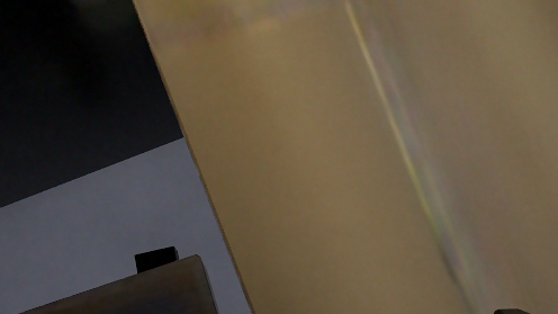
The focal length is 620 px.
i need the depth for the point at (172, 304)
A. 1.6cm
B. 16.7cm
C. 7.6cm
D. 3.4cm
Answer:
B
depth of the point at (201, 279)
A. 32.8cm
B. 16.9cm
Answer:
B
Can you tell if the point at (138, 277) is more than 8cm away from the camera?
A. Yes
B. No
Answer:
A
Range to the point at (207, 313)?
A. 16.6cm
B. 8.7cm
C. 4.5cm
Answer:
A
